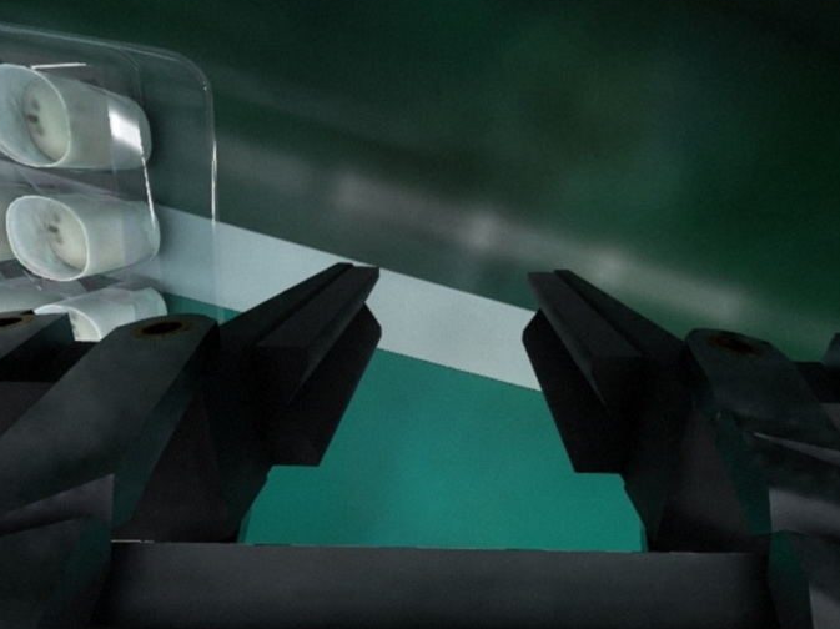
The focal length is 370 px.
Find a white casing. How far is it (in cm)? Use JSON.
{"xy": [56, 137], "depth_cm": 13.2}
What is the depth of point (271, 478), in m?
0.215
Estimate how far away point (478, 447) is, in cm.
20.9
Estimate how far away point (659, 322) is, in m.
0.185
